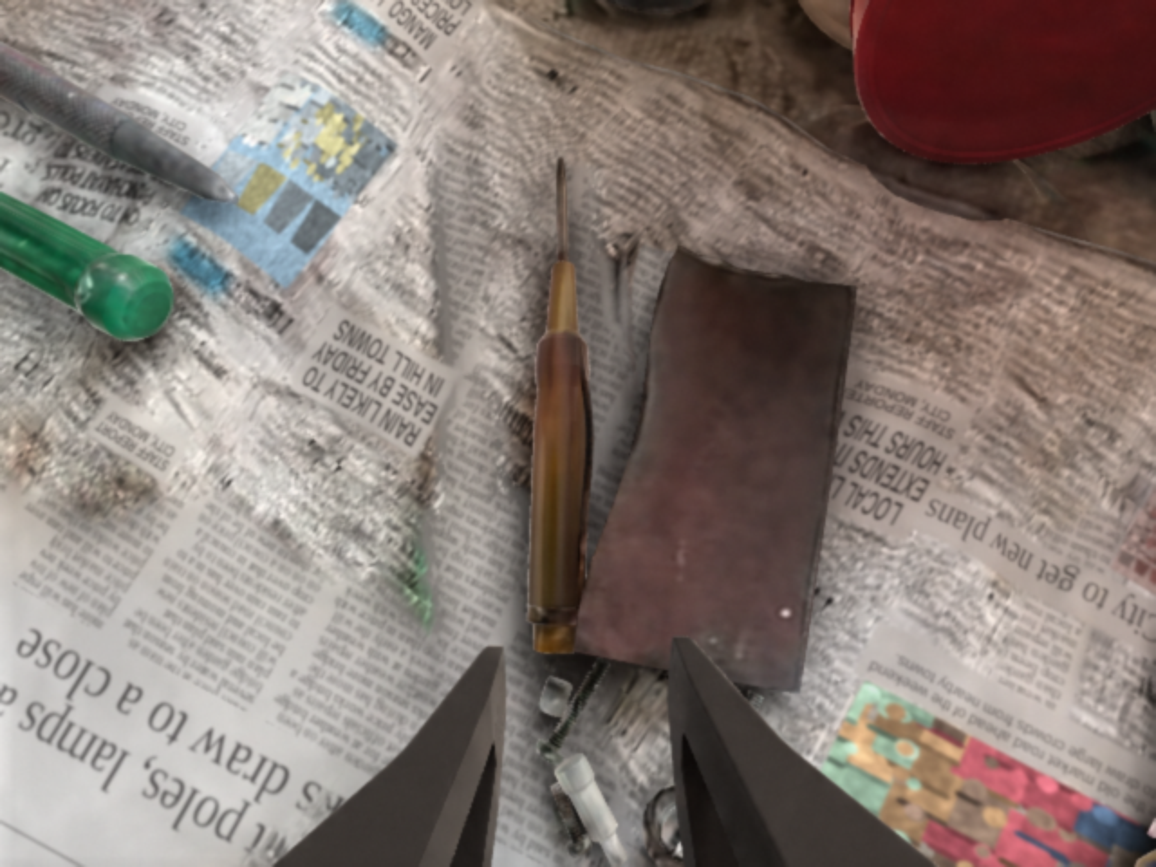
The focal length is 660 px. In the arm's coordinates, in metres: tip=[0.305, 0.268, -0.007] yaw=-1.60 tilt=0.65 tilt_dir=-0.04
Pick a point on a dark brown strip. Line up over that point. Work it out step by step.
Dark brown strip: pixel (674, 559)
Going straight down, the gripper lands at: (583, 650)
Gap right in the picture: about 0.020 m
Gap up in the picture: about 0.020 m
Picture right, in the arm's axes = (cos(yaw), sin(yaw)) = (cos(-1.60), sin(-1.60)) = (-0.029, -1.000)
Picture up, in the arm's axes = (-sin(yaw), cos(yaw)) = (1.000, -0.029)
Move = gap right * picture right + gap up * picture up = 0.020 * (-0.029, -1.000) + 0.020 * (1.000, -0.029) = (0.019, -0.021) m
Target = tip + move = (0.305, 0.268) + (0.019, -0.021) = (0.324, 0.247) m
Length of the move = sqrt(0.019^2 + (-0.021)^2) = 0.028 m
Already lined up (within 0.02 m)? 0.028 >= 0.02, so no
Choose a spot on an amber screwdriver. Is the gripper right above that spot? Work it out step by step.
Amber screwdriver: pixel (559, 604)
Going straight down, the gripper lands at: (583, 650)
Gap right in the picture: about -0.005 m
Gap up in the picture: about 0.010 m
Picture right, in the arm's axes = (cos(yaw), sin(yaw)) = (cos(-1.60), sin(-1.60)) = (-0.029, -1.000)
Picture up, in the arm's axes = (-sin(yaw), cos(yaw)) = (1.000, -0.029)
Move = gap right * picture right + gap up * picture up = -0.005 * (-0.029, -1.000) + 0.010 * (1.000, -0.029) = (0.010, 0.005) m
Target = tip + move = (0.305, 0.268) + (0.010, 0.005) = (0.315, 0.273) m
Length of the move = sqrt(0.010^2 + 0.005^2) = 0.011 m
Lined up (within 0.02 m)? 0.011 < 0.02, so yes
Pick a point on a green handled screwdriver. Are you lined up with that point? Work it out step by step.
Green handled screwdriver: pixel (125, 313)
Going straight down, the gripper lands at: (583, 650)
Gap right in the picture: about -0.109 m
Gap up in the picture: about 0.076 m
Picture right, in the arm's axes = (cos(yaw), sin(yaw)) = (cos(-1.60), sin(-1.60)) = (-0.029, -1.000)
Picture up, in the arm's axes = (-sin(yaw), cos(yaw)) = (1.000, -0.029)
Move = gap right * picture right + gap up * picture up = -0.109 * (-0.029, -1.000) + 0.076 * (1.000, -0.029) = (0.079, 0.107) m
Target = tip + move = (0.305, 0.268) + (0.079, 0.107) = (0.384, 0.375) m
Length of the move = sqrt(0.079^2 + 0.107^2) = 0.133 m
Lined up (within 0.02 m)? 0.133 >= 0.02, so no
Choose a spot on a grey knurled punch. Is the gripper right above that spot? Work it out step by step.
Grey knurled punch: pixel (58, 107)
Going straight down, the gripper lands at: (583, 650)
Gap right in the picture: about -0.137 m
Gap up in the picture: about 0.133 m
Picture right, in the arm's axes = (cos(yaw), sin(yaw)) = (cos(-1.60), sin(-1.60)) = (-0.029, -1.000)
Picture up, in the arm's axes = (-sin(yaw), cos(yaw)) = (1.000, -0.029)
Move = gap right * picture right + gap up * picture up = -0.137 * (-0.029, -1.000) + 0.133 * (1.000, -0.029) = (0.137, 0.133) m
Target = tip + move = (0.305, 0.268) + (0.137, 0.133) = (0.442, 0.401) m
Length of the move = sqrt(0.137^2 + 0.133^2) = 0.191 m
Lined up (within 0.02 m)? 0.191 >= 0.02, so no
